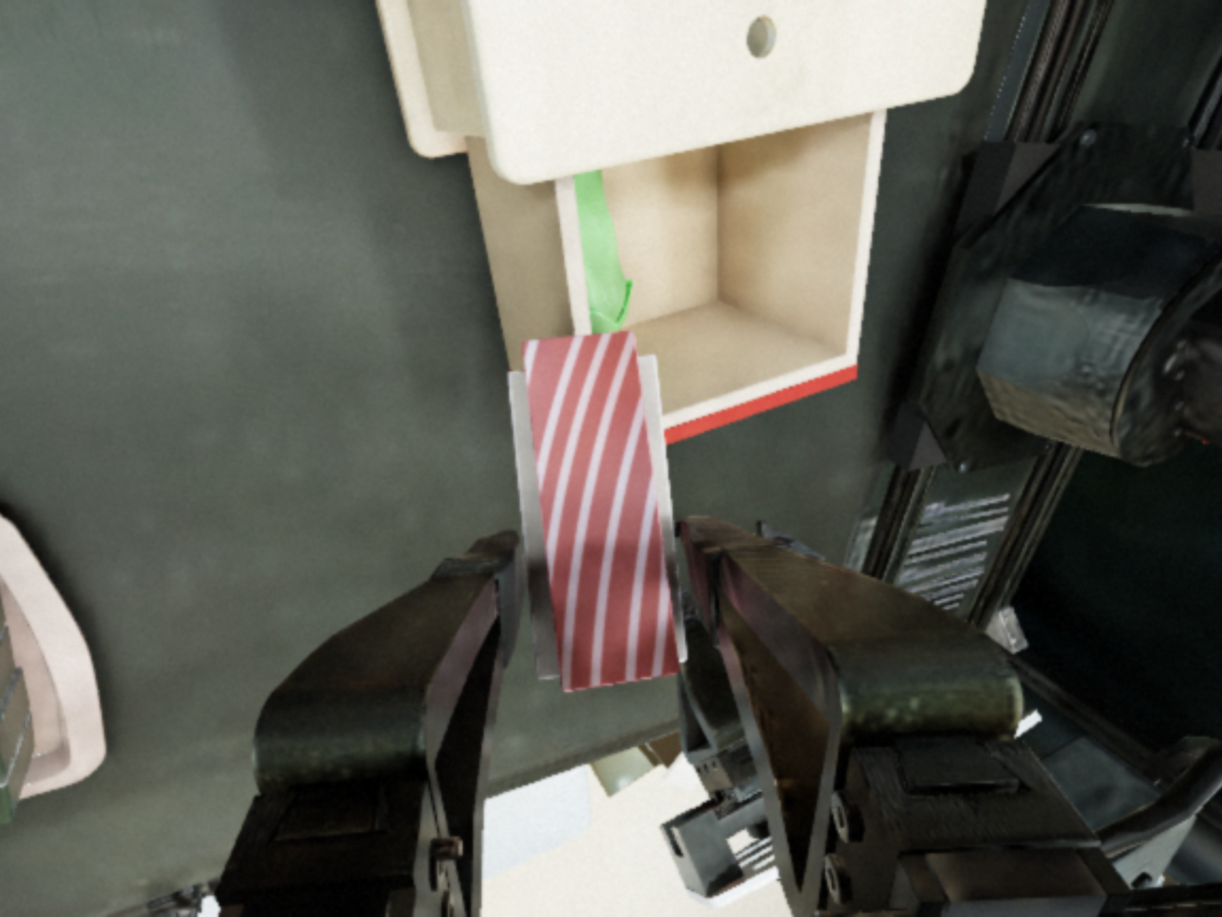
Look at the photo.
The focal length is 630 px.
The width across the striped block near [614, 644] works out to 2.5 cm.
